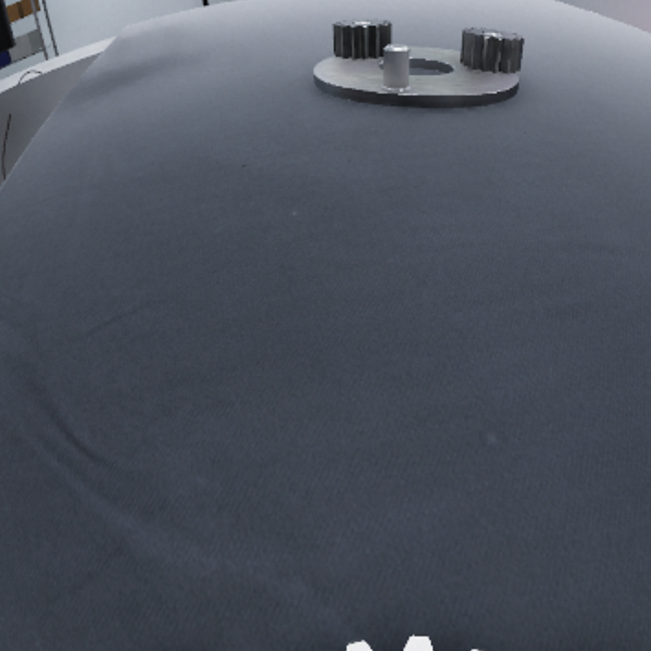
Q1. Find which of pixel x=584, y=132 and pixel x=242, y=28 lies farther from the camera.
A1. pixel x=242, y=28

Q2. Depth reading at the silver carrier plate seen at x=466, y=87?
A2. 256 mm

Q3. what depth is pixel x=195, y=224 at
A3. 178 mm

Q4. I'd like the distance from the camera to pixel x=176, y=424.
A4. 113 mm

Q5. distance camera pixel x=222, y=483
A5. 101 mm

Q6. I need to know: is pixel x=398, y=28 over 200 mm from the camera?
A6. yep

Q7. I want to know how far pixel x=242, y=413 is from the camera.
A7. 114 mm

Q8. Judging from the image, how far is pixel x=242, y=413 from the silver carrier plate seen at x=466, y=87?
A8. 239 mm

